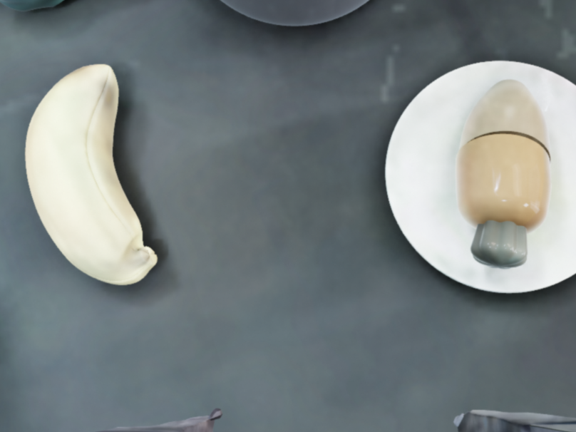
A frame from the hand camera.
up or down in the cam view to aim at the grey pot at <303, 3>

Up

If the end effector travels 10 centimetres straight along where it's pointed, does it stop short of the yellow banana at <82, 209>? Reply YES or NO.

YES

Please estimate the fingertips' distance from the spot at <301, 212>. Answer in centimetres. A rough figure will do. Don't use digits.

Seventeen centimetres

